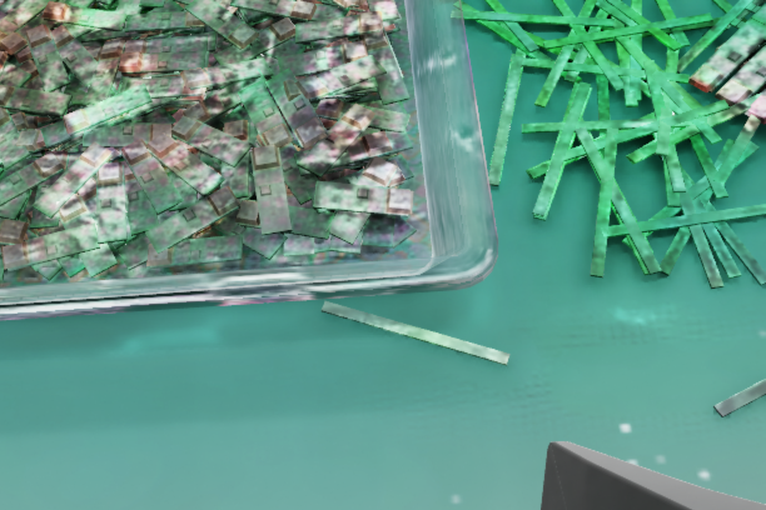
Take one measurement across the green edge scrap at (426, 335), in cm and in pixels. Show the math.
Physical size ≈ 6.2 cm
Edge pixels: (323, 306), (507, 359)
Apparent size = √((507 − 323)² + (359 − 306)²) = 191 px
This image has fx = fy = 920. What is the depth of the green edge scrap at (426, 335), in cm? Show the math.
Distance = focal length × physical size / apparent size = 920 × 6.2 / 191 = 29.9 cm
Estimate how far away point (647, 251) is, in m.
0.296
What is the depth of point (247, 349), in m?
0.301
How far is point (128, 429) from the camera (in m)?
0.291
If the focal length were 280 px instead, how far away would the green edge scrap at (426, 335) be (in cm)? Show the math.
Distance = focal length × physical size / apparent size = 280 × 6.2 / 191 = 9.1 cm
